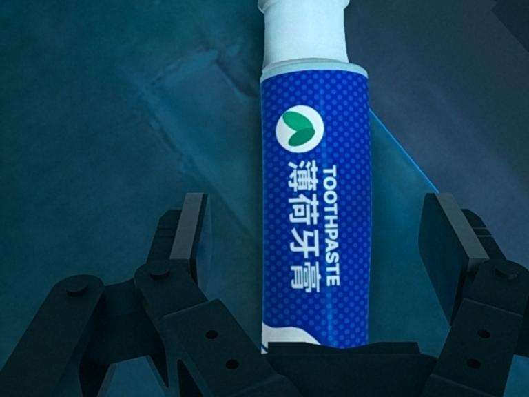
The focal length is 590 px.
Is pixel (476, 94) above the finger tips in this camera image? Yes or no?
Yes
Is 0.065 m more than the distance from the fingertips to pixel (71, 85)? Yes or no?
No
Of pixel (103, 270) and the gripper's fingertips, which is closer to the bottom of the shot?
Pixel (103, 270)
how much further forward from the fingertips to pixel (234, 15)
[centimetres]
7.8
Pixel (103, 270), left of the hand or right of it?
left
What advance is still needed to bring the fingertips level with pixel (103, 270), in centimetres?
1.9
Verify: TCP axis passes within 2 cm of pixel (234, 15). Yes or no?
No
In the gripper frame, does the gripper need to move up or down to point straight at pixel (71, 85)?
up
